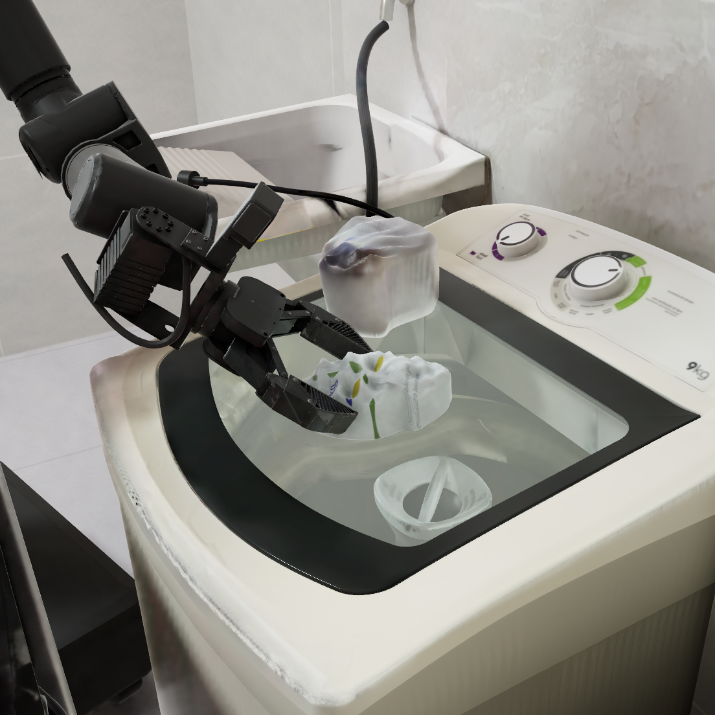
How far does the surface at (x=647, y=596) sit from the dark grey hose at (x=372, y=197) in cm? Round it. 73 cm.
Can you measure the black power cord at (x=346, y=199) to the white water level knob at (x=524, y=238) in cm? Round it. 31 cm.
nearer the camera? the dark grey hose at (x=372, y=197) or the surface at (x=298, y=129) The dark grey hose at (x=372, y=197).
